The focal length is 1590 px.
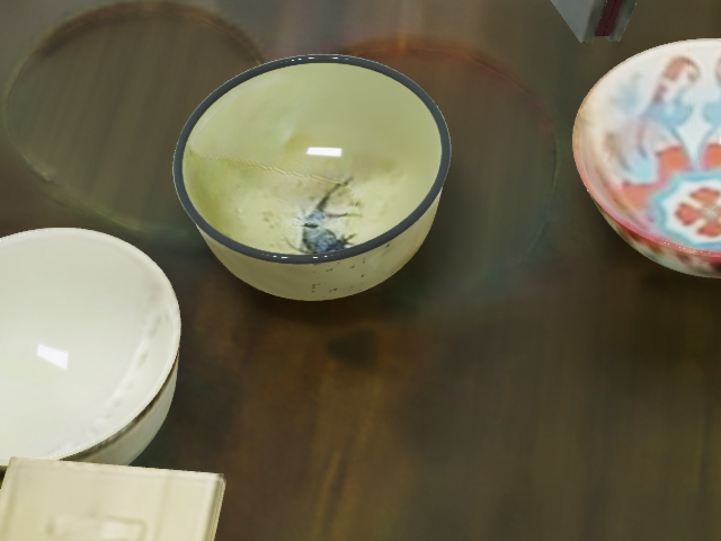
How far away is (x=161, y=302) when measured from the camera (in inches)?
24.43

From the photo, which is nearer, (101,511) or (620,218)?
(101,511)

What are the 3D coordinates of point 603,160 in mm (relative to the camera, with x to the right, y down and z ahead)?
(103, -47, 672)

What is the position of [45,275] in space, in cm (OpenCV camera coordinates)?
(-12.8, 0.2, 64.5)

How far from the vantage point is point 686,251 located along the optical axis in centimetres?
61.1

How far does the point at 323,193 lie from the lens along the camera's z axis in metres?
0.70

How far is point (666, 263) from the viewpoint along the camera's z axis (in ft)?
2.08

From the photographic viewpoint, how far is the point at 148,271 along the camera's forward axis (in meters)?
0.62

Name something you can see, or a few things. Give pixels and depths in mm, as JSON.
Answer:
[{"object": "green bowl", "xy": [296, 149], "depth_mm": 703}]

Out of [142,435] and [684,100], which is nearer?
[142,435]

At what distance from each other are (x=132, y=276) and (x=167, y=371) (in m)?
0.06

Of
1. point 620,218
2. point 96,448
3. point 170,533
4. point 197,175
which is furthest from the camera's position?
point 197,175

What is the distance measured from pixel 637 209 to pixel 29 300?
0.26 m

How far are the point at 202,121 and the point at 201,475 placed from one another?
221 millimetres

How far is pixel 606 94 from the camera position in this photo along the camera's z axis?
2.207ft

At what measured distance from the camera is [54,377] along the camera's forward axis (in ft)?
2.12

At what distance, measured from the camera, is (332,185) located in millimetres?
697

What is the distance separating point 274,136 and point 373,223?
62 millimetres
